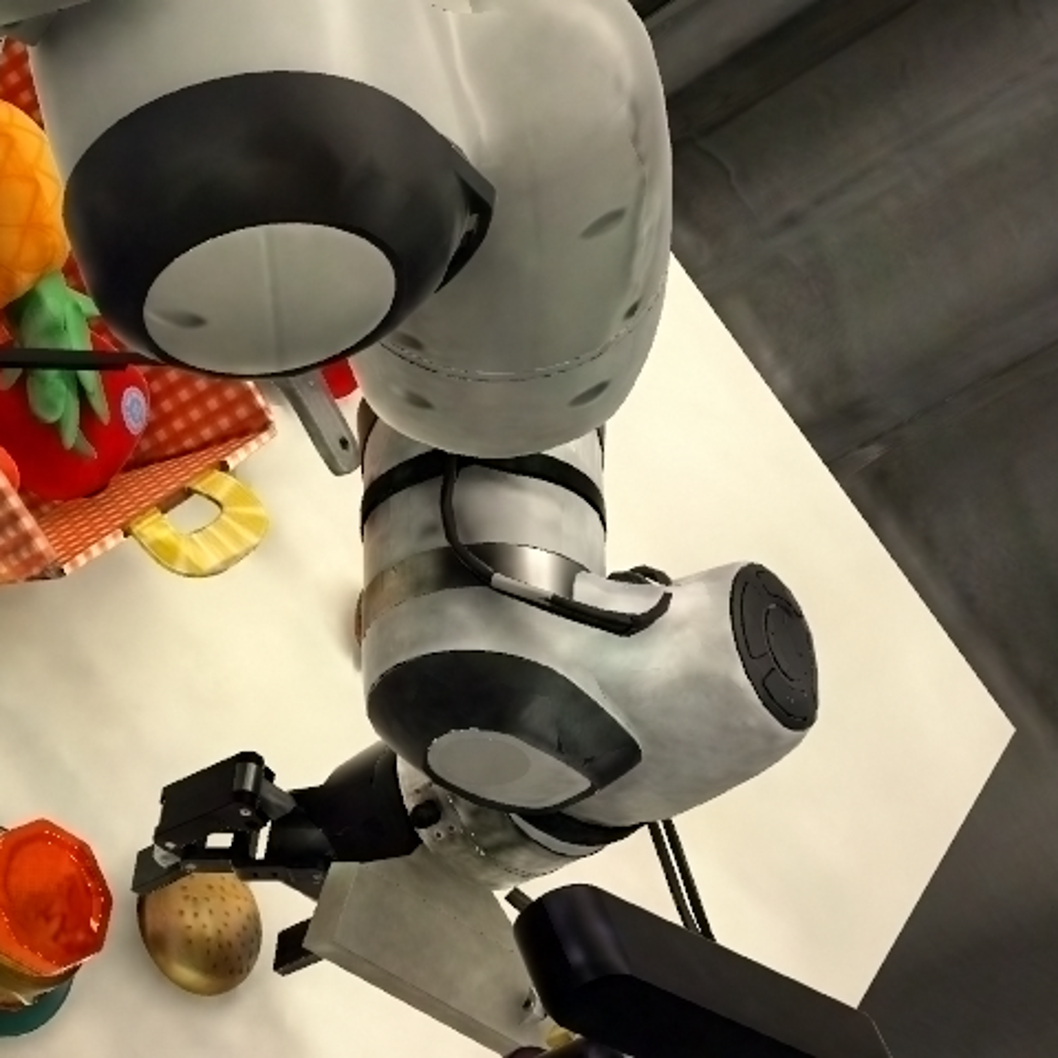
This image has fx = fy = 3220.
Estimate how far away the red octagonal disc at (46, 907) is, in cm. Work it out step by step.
Actual size ~ 6.3 cm
Endpoints: (12, 829), (72, 967)
Apparent size = sqrt((72 - 12)**2 + (967 - 829)**2) = 150 px
Distance from the camera = focal length * actual size / apparent size = 3220 * 6.3 / 150 = 135.2 cm
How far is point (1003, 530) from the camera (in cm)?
239.1
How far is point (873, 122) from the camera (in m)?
2.354
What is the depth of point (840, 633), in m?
1.932
